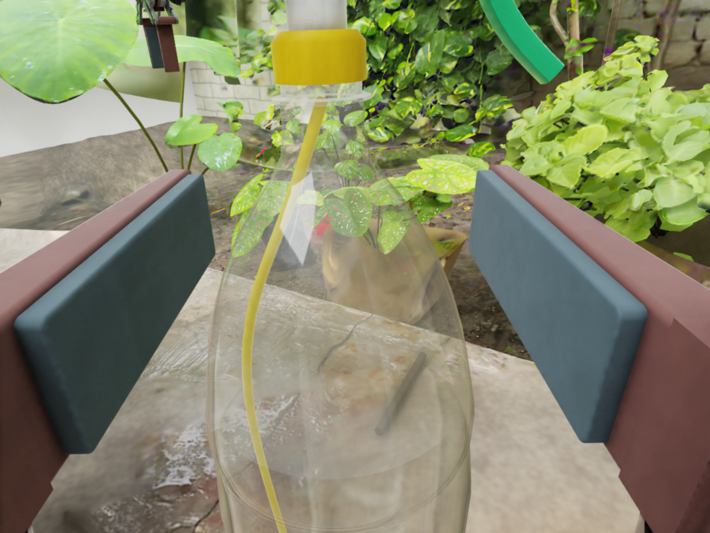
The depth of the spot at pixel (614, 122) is 482 millimeters.
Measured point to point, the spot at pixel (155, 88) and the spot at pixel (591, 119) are 1501 millimeters apart.
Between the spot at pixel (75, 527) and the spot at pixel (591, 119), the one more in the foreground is the spot at pixel (75, 527).
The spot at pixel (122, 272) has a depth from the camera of 64 millimeters.
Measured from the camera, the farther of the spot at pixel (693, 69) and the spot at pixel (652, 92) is the spot at pixel (693, 69).
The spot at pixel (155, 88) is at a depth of 1577 millimeters.
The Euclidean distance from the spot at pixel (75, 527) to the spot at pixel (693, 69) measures 2011 millimeters.
